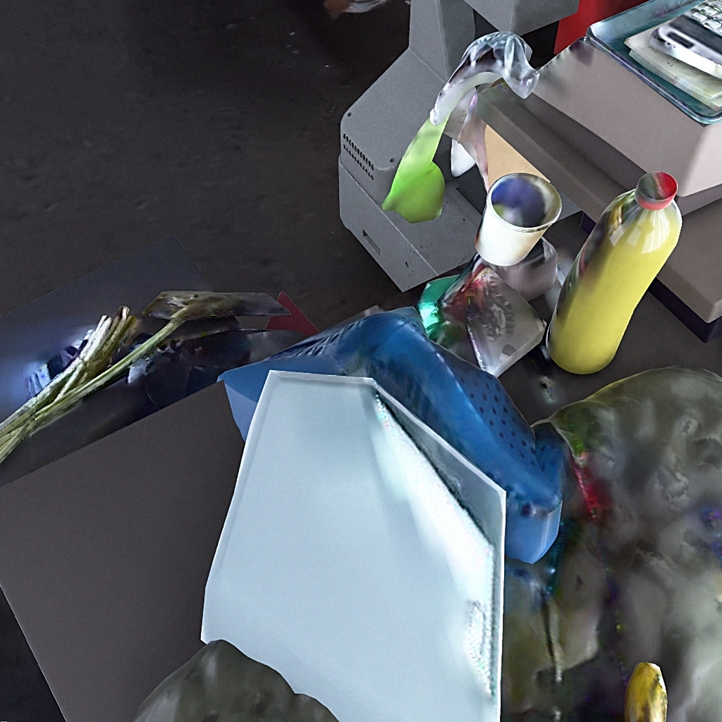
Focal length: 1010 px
From where the picture was taken, the spot at pixel (x=418, y=605) is about 92 cm away.
The white box at (x=352, y=522) sits 97 cm from the camera.
The scene depth at the spot at pixel (x=290, y=318) is 185 cm.
From the lens, the spot at pixel (x=478, y=664) is about 88 cm away.
From the viewpoint of this photo, the spot at pixel (x=301, y=672) is 90 cm away.
The spot at pixel (x=358, y=553) lies at roughly 95 cm from the camera.
